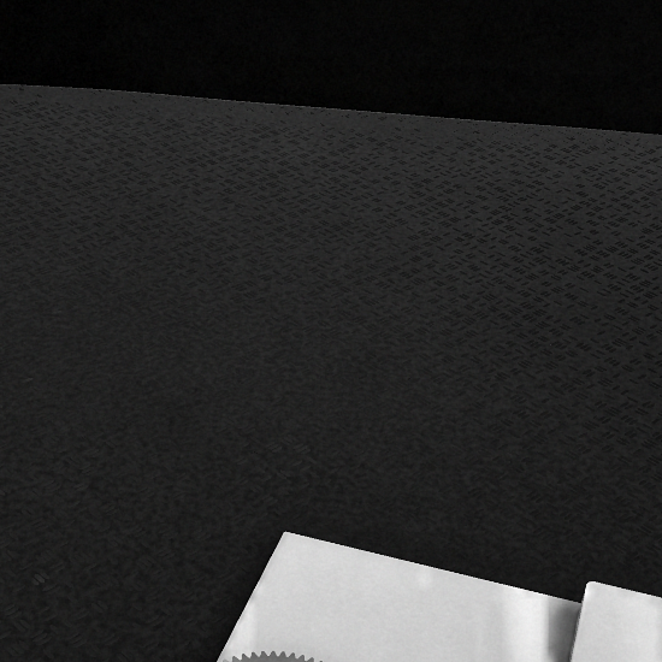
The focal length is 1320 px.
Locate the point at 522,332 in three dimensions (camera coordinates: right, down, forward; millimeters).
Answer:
(93, 1, 638)

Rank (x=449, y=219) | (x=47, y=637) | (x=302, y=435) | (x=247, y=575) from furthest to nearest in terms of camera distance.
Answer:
(x=449, y=219) > (x=302, y=435) > (x=247, y=575) > (x=47, y=637)

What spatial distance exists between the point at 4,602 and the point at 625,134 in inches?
21.35

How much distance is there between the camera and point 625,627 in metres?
0.438

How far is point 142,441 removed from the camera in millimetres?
544

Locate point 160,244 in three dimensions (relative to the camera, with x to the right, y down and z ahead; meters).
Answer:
(-0.088, -0.044, 0.688)

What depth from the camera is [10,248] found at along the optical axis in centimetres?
67.4

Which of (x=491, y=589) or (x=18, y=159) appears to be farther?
(x=18, y=159)

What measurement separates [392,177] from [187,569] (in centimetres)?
35.9

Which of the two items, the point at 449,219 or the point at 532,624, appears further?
the point at 449,219

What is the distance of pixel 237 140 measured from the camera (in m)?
0.810

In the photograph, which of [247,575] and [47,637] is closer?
[47,637]

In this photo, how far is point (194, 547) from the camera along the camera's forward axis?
1.608ft

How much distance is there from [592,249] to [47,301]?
0.951ft

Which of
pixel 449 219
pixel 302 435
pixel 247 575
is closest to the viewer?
pixel 247 575

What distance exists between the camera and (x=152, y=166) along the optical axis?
2.525ft

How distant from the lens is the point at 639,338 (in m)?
0.640

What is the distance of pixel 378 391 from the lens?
58.6 cm

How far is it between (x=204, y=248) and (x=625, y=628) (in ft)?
1.088

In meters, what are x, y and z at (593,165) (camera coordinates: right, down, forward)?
(0.161, -0.101, 0.812)

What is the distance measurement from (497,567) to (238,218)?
11.64 inches

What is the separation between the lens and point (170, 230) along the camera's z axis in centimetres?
70.3

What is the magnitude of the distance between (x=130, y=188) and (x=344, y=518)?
0.301 m
